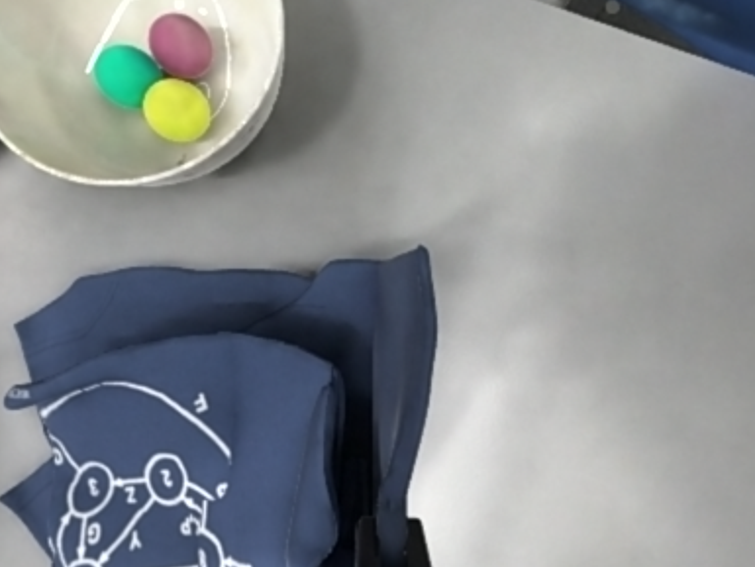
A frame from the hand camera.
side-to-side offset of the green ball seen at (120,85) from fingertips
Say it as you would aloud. Left one hundred sixty-three millimetres.
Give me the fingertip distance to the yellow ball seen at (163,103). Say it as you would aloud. Two hundred fifty-two millimetres.
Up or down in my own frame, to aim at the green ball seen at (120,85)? Up.
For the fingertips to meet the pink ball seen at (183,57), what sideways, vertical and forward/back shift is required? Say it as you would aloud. Left one hundred twenty-seven millimetres; up two hundred twenty-six millimetres; forward one hundred two millimetres.
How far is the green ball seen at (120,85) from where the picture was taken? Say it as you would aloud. Two hundred thirty millimetres.
